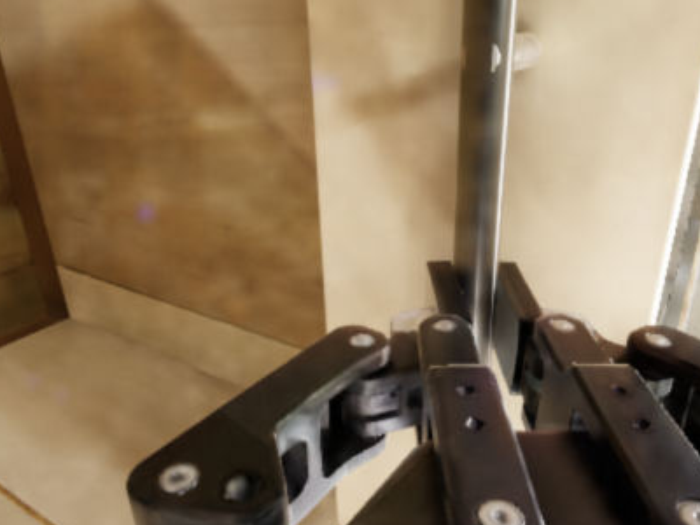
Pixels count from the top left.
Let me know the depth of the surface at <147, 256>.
63.7 centimetres.
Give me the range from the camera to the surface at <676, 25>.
13.2 centimetres.
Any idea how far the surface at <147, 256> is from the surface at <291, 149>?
25.7 centimetres.
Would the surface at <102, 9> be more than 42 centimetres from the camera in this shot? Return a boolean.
True
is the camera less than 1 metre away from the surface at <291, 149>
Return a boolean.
True
